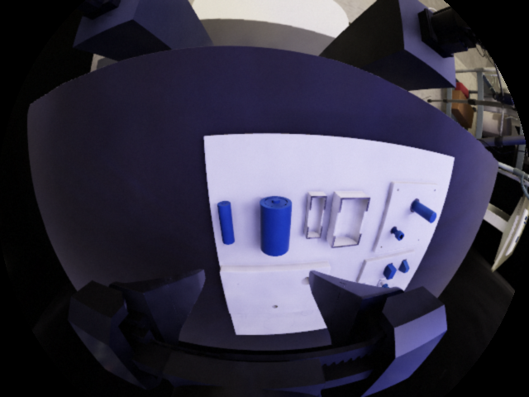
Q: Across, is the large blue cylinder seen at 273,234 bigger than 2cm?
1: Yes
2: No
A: 1
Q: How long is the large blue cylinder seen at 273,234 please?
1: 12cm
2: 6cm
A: 2
